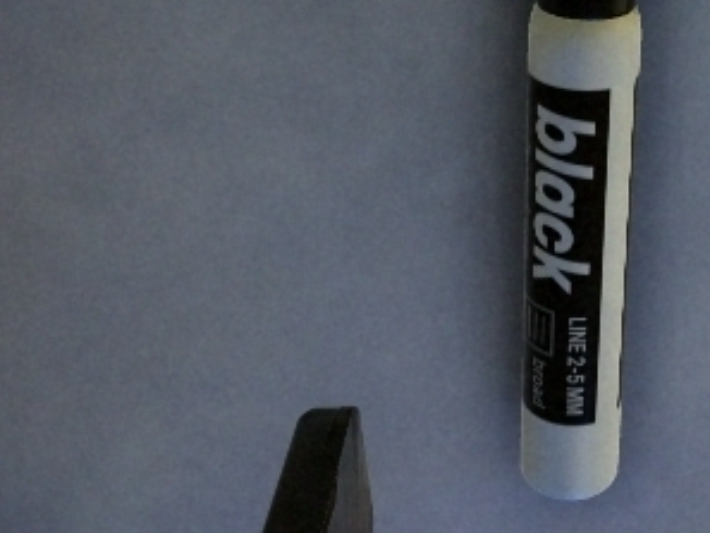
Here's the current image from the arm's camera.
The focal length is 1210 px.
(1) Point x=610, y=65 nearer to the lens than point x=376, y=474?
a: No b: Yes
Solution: b: Yes
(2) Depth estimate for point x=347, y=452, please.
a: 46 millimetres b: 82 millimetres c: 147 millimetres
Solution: c: 147 millimetres
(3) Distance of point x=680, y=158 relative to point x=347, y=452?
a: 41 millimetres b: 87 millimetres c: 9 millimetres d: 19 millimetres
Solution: b: 87 millimetres
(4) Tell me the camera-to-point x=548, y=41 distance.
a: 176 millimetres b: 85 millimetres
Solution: a: 176 millimetres
